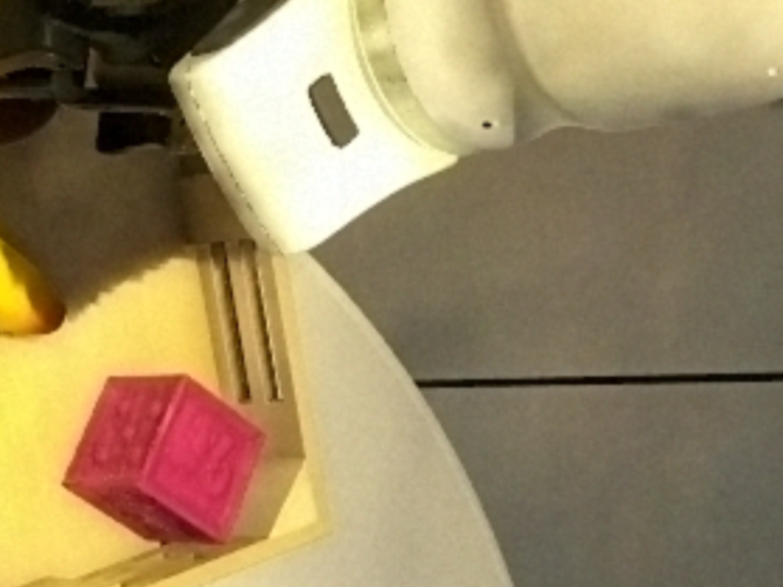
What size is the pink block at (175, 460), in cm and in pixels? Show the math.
True size ≈ 7.4 cm
Endpoints: (87, 422), (245, 491)
Size in the image = sqrt((245 - 87)^2 + (491 - 422)^2) = 172 px
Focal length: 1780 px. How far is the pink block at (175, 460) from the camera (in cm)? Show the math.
Depth = focal length * true size / size in the image = 1780 * 7.4 / 172 = 76.6 cm
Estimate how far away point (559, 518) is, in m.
1.367
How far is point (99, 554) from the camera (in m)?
0.766
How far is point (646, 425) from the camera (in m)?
1.312
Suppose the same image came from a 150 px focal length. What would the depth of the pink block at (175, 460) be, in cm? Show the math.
Depth = focal length * true size / size in the image = 150 * 7.4 / 172 = 6.5 cm
